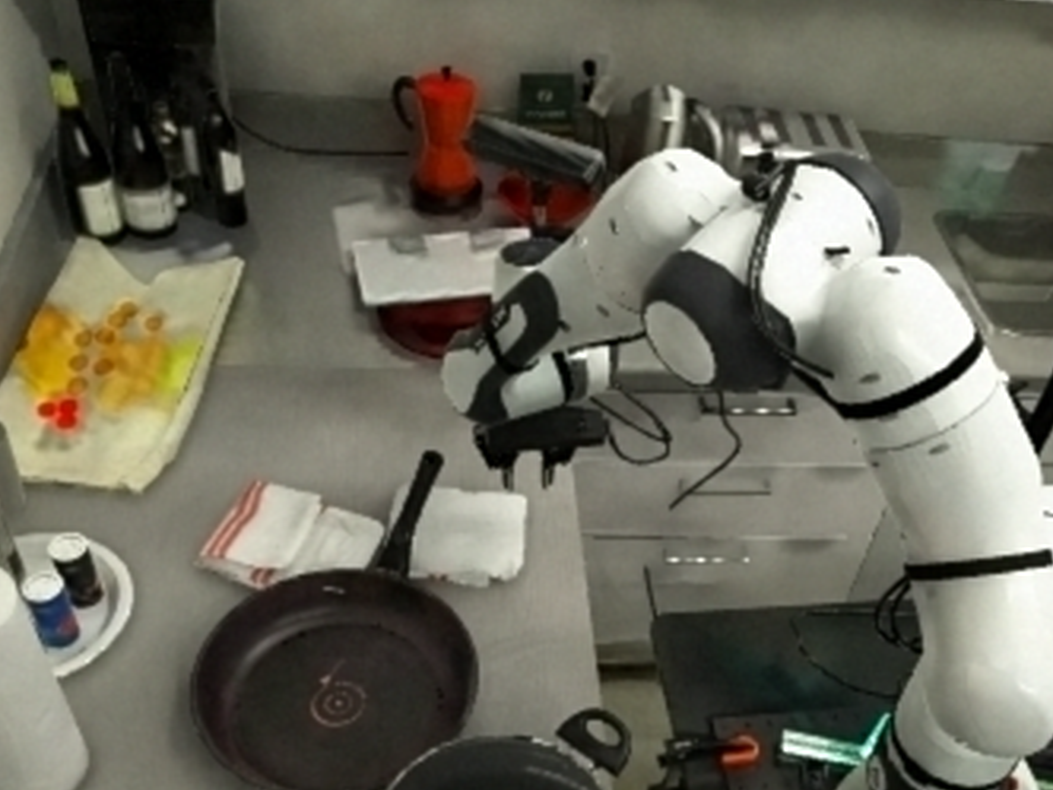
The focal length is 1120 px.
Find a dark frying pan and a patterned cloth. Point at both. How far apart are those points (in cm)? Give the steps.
Dark frying pan: pixel (296, 721), depth ≈ 126.6 cm
Patterned cloth: pixel (84, 369), depth ≈ 157.6 cm
Difference across the image ≈ 59.9 cm
Depth difference = 157.6 − 126.6 = 31.0 cm
Distance = √(difference across the image² + depth difference²) = √(59.9² + 31.0²) = 67.4 cm
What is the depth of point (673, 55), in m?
2.044
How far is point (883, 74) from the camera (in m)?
2.129
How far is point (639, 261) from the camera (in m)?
0.851
